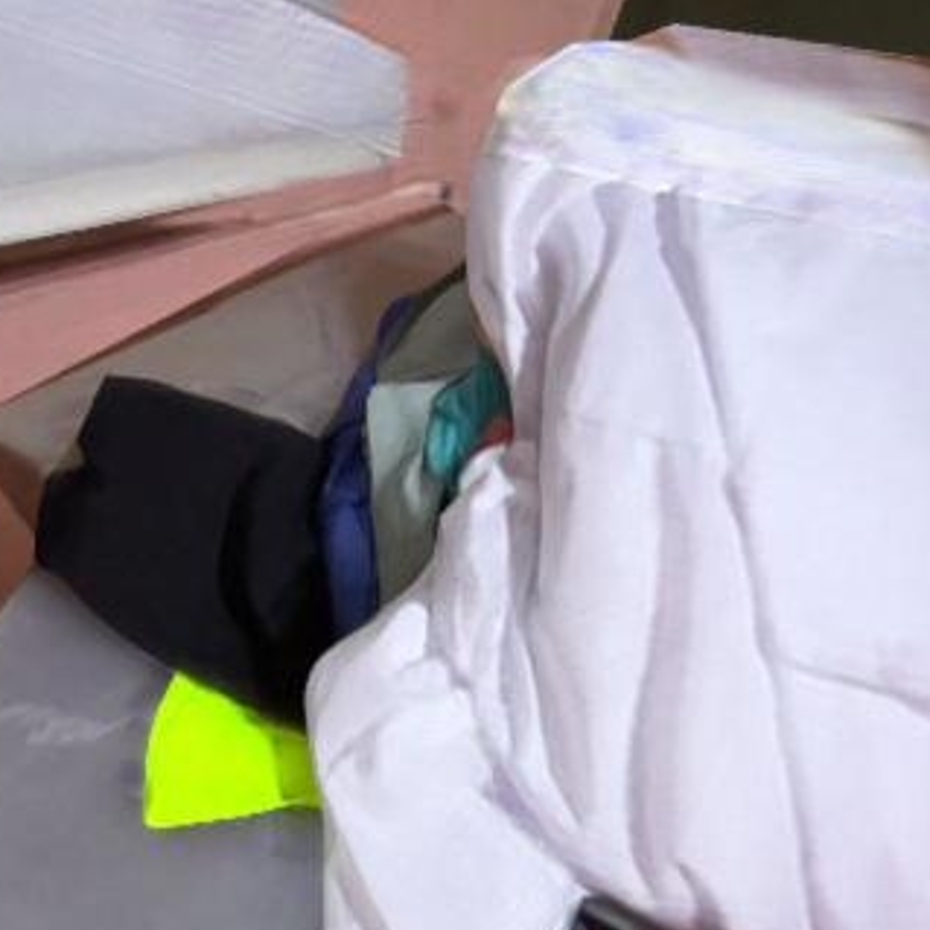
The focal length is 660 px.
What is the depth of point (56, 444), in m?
0.46
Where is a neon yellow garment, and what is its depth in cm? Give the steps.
Position in the image: (190, 747)
Endpoints: (149, 754), (294, 738)
Size in pixels = sqrt((294 - 149)^2 + (754 - 738)^2) = 146 px
Actual size ≈ 7.0 cm
Depth = focal length * actual size / size in pixels = 660 * 7.0 / 146 = 31.6 cm
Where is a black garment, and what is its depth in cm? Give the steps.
Position in the image: (188, 488)
Endpoints: (151, 655), (279, 417)
Size in pixels = sqrt((279 - 151)^2 + (655 - 417)^2) = 270 px
Actual size ≈ 16.1 cm
Depth = focal length * actual size / size in pixels = 660 * 16.1 / 270 = 39.4 cm
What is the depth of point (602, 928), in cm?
22.7
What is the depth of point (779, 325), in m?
0.21
